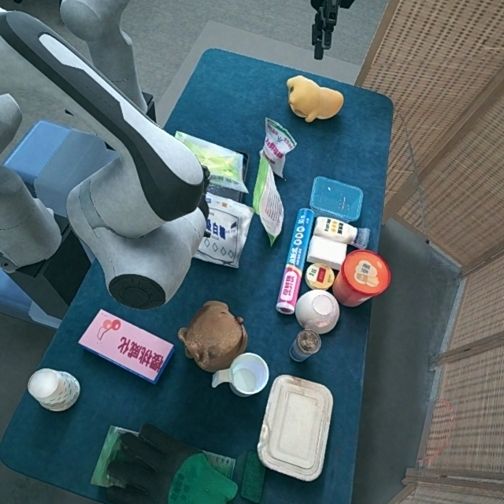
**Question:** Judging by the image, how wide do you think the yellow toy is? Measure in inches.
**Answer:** 4.2

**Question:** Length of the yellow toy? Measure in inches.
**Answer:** 6.7

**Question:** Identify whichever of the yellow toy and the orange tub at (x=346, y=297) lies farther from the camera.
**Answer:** yellow toy

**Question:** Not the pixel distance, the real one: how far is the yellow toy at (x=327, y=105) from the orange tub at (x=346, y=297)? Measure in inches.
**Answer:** 25.1

